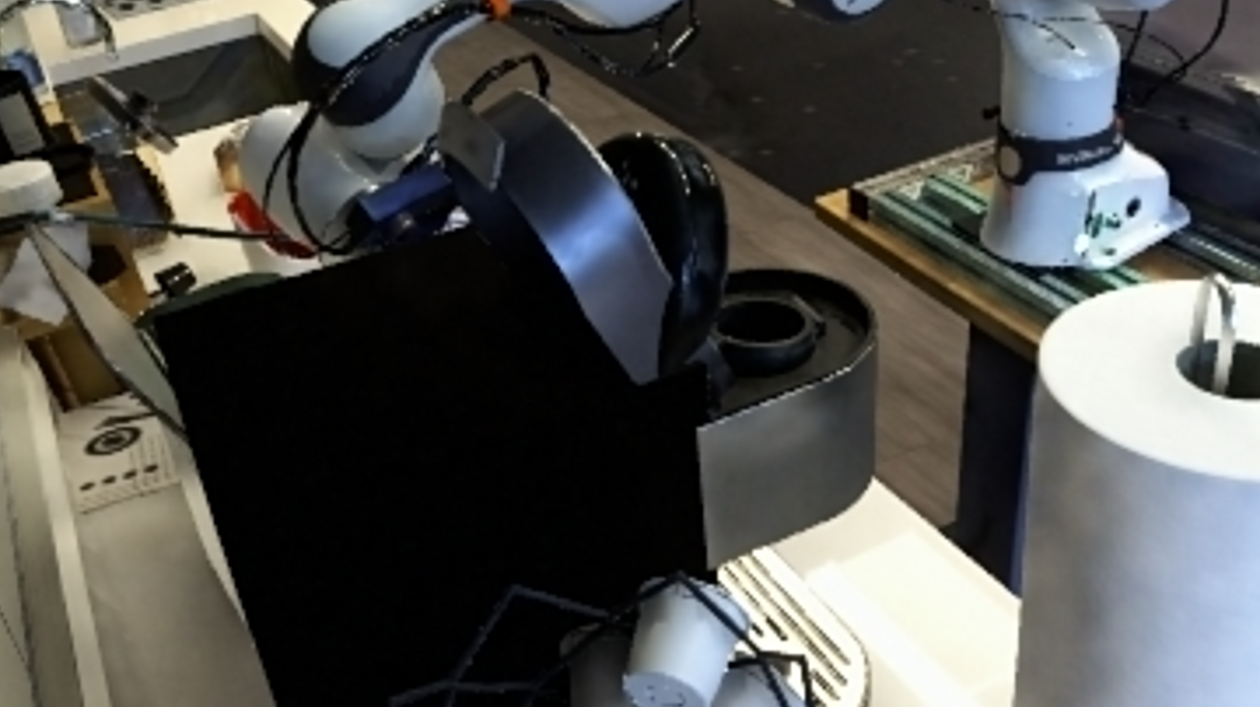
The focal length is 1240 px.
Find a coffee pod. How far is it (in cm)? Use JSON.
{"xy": [691, 638], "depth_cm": 51.9}
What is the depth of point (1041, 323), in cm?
132.4
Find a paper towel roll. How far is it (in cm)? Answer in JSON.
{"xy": [1254, 495], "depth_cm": 45.3}
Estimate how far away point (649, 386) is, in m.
0.550
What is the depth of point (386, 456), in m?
0.529
